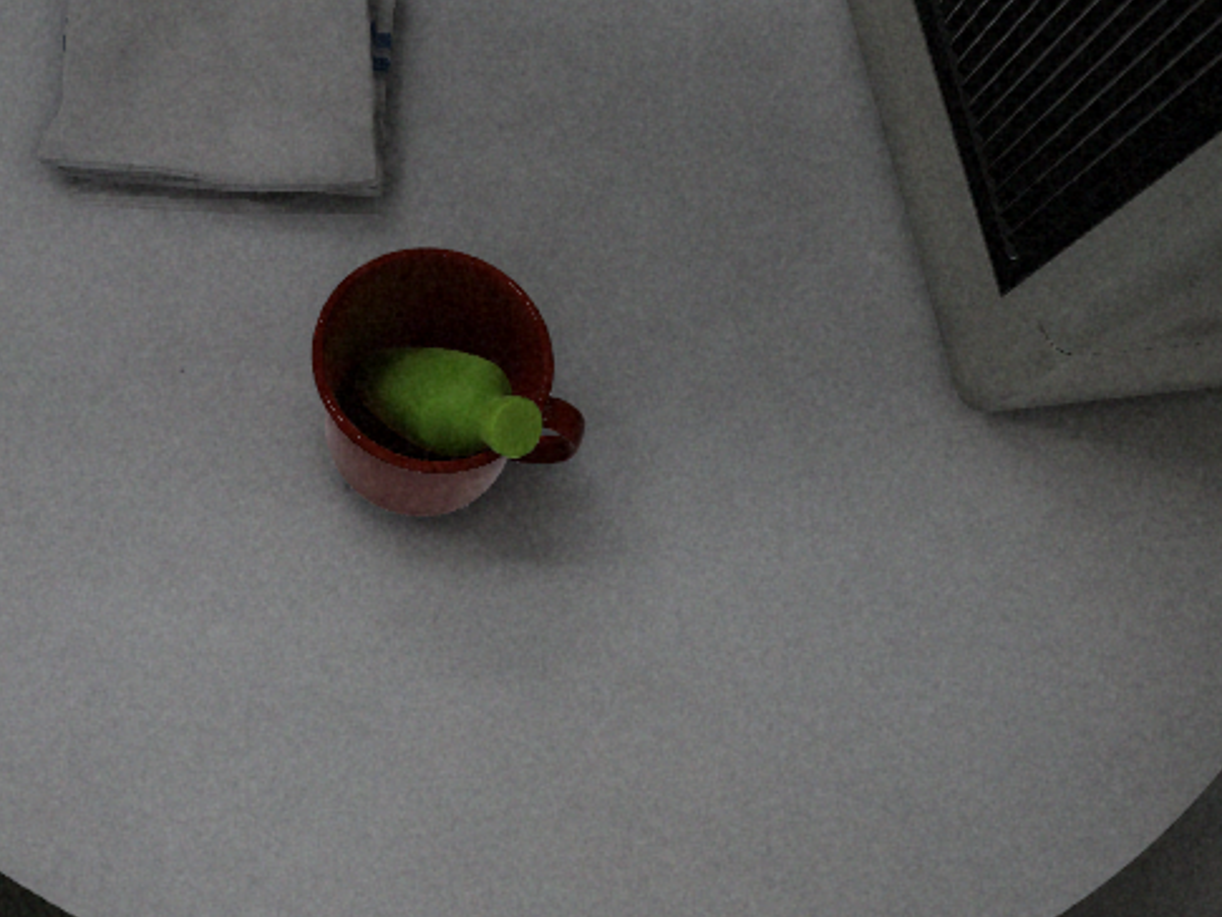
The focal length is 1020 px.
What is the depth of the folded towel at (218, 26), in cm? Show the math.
Actual span ≈ 14.7 cm
Edge pixels: (65, 18), (392, 37)
Span in the image = sqrt((392 - 65)^2 + (37 - 18)^2) = 328 px
Distance = focal length * actual span / span in the image = 1020 * 14.7 / 328 = 45.7 cm
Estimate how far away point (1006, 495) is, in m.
0.505
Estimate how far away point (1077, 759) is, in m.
0.477
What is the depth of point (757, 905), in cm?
43.4
